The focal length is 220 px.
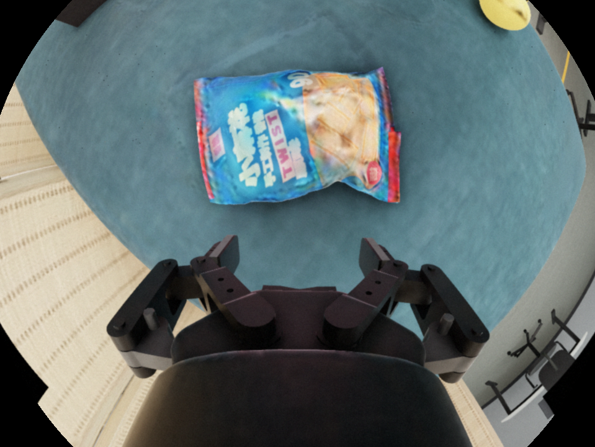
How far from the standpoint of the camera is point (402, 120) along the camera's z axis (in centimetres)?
17.7

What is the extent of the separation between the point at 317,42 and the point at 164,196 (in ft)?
0.716

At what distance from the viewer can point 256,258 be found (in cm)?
22.3

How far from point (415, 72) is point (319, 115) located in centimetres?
12.7

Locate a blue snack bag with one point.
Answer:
[247,161]

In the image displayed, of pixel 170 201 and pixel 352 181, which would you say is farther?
pixel 170 201

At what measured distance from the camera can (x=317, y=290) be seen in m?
0.087

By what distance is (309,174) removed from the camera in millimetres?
159

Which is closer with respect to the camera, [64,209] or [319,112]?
[319,112]

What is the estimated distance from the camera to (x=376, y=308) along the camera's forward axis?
6.6 centimetres

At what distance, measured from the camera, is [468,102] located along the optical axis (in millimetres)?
164

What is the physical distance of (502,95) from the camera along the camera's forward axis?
15.4 cm

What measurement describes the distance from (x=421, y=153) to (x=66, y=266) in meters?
0.546

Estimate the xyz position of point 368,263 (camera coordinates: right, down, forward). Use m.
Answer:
(0.044, 0.025, 0.130)

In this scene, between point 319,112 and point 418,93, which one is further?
point 418,93

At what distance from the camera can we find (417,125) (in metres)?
0.178

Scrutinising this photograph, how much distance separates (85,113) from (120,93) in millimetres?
74

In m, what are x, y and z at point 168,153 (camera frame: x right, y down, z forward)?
(-0.132, -0.071, 0.189)
